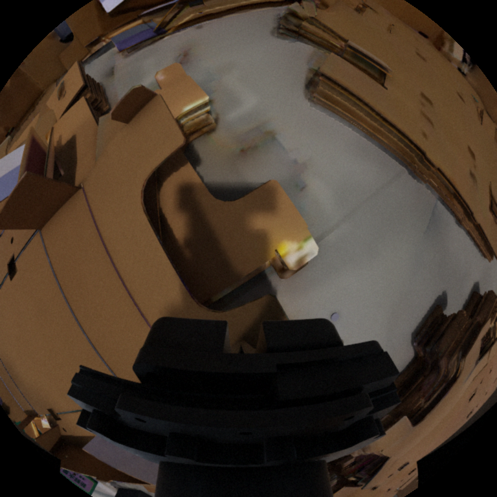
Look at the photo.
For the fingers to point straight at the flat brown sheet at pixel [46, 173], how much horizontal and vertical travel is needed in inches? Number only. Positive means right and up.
-8.2, 6.0
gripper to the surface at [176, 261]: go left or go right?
left
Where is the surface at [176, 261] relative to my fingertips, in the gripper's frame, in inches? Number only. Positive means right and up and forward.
-2.5, 1.6, 2.6
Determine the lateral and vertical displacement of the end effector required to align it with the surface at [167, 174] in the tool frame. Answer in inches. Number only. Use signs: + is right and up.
-2.9, 4.9
